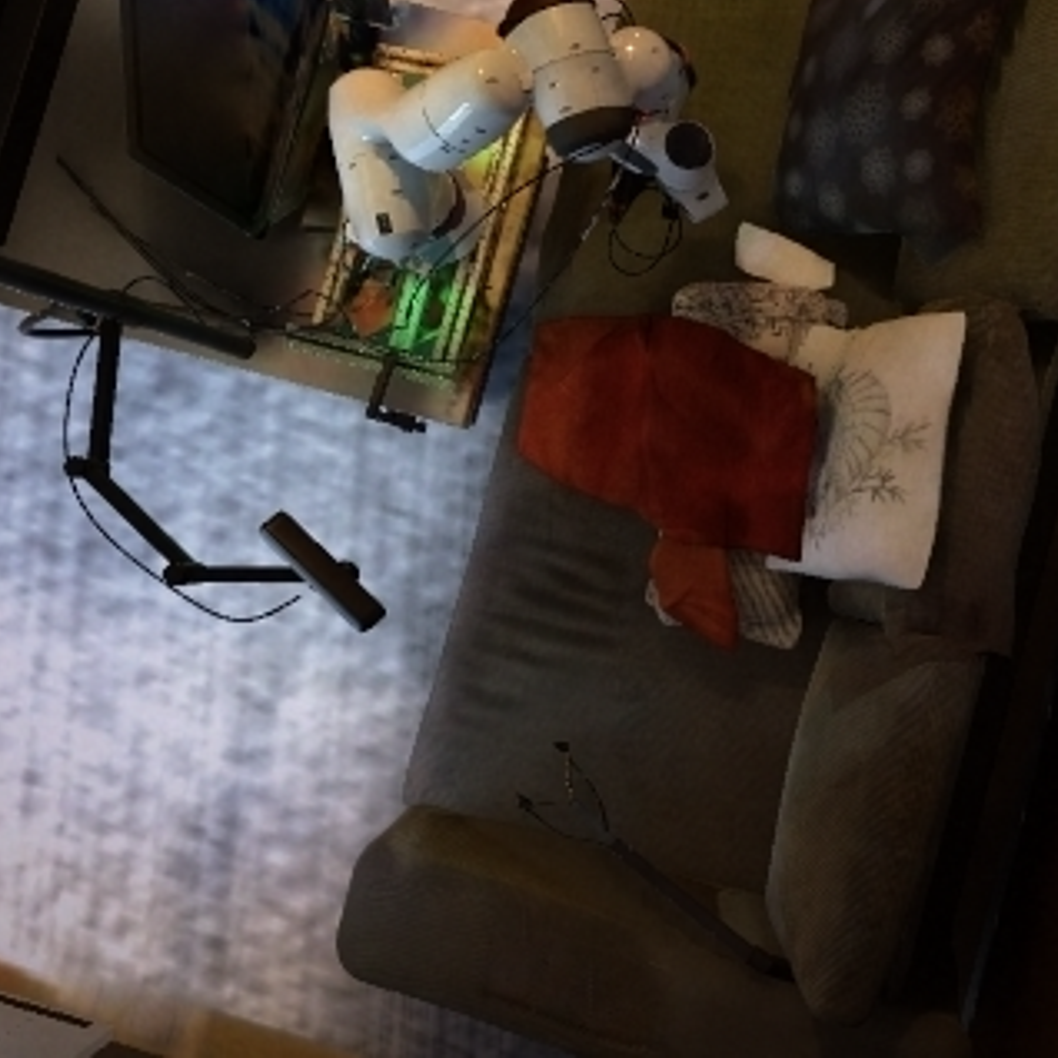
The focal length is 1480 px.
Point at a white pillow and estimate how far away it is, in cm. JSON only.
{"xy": [896, 434], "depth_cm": 216.0}
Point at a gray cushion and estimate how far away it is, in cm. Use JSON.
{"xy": [883, 776], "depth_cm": 209.5}
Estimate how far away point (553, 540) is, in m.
2.596
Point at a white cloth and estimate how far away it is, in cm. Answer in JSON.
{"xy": [803, 271], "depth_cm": 261.4}
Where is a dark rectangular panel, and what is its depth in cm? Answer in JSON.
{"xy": [207, 104], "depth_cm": 219.5}
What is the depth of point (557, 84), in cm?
175.0
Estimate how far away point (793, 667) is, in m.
2.572
